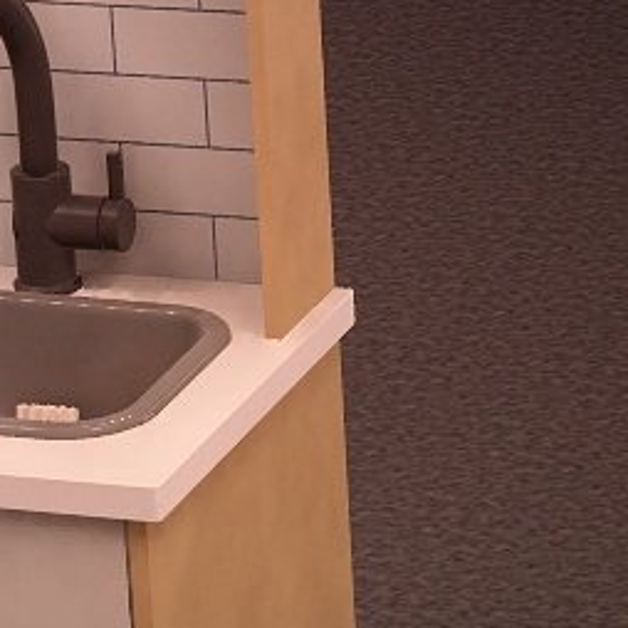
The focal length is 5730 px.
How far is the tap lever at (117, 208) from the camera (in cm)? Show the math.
True span ~ 5.3 cm
Endpoints: (117, 150), (117, 252)
Span in the image = 252 - 150 = 102 px
Distance from the camera = focal length * true span / span in the image = 5730 * 5.3 / 102 = 297.7 cm
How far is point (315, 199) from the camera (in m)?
2.937
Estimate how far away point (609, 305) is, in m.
4.753
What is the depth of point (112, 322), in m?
2.961
